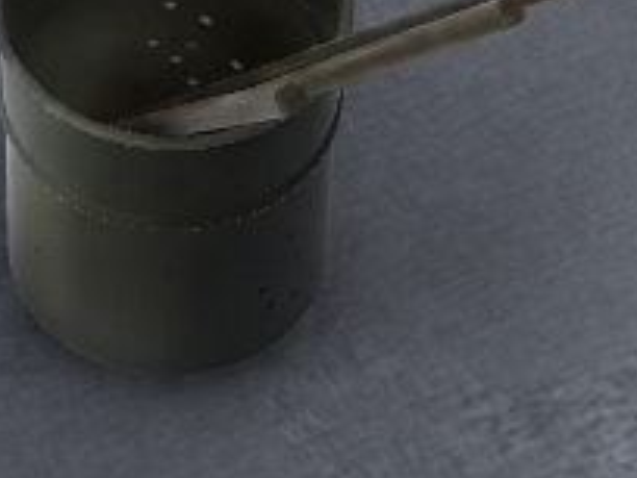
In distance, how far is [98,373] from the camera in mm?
1465

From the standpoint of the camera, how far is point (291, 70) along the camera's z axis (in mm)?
1393

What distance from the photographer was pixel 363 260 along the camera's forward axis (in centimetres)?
148.6

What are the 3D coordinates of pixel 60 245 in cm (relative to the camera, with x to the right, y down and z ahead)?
(-6.0, 0.1, 143.4)

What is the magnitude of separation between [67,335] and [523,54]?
5.65 inches

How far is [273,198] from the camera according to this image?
1415mm

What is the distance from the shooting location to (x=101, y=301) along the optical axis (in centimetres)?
144.3

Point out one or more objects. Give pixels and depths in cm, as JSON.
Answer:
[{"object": "dark brown chopstick", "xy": [513, 14], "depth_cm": 126.9}]

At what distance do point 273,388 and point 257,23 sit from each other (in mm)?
87

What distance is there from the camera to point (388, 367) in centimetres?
146.9

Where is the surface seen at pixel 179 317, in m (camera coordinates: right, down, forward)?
(-0.033, 0.018, 1.442)

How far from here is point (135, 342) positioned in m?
1.45

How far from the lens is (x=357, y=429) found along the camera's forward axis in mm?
1458
